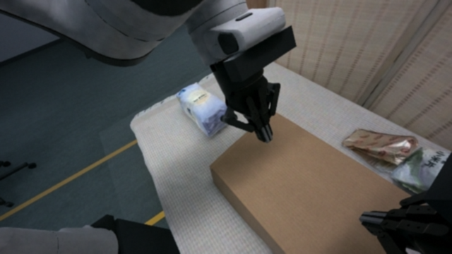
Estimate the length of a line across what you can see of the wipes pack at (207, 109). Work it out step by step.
Actual size ≈ 21.4 cm
Edges: (186, 87), (223, 127)
Size in the image = √((223 − 186)² + (127 − 87)²) = 54 px
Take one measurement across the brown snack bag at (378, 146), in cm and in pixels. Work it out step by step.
Actual size ≈ 10.7 cm
Edges: (375, 169), (381, 132)
Size in the image = √((381 − 375)² + (169 − 132)²) = 37 px
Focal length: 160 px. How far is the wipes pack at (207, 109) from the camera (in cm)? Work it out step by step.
Distance from the camera = focal length × actual size ÷ size in the image = 160 × 21.4 ÷ 54 = 63.4 cm
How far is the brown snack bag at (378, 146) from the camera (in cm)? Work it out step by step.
Distance from the camera = focal length × actual size ÷ size in the image = 160 × 10.7 ÷ 37 = 46.3 cm
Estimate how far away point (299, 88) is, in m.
0.67
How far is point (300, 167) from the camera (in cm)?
37.2
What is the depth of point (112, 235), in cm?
42.2
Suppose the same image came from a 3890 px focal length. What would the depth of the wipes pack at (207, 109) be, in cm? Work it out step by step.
Distance from the camera = focal length × actual size ÷ size in the image = 3890 × 21.4 ÷ 54 = 1541.6 cm
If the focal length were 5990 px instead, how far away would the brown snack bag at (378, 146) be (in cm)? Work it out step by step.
Distance from the camera = focal length × actual size ÷ size in the image = 5990 × 10.7 ÷ 37 = 1732.2 cm
